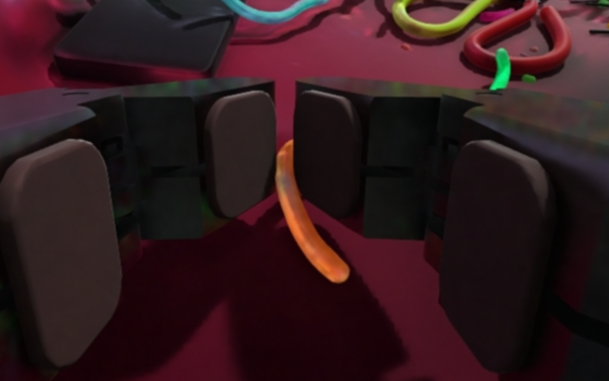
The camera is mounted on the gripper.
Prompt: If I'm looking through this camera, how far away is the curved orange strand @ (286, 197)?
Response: About 5.1 inches

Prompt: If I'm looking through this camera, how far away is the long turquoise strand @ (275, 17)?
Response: About 9.4 inches

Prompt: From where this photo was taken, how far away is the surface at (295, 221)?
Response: About 5.1 inches

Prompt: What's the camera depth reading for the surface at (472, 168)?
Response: About 2.6 inches

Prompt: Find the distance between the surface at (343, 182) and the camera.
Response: About 4.2 inches

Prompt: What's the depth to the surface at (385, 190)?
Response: About 4.1 inches

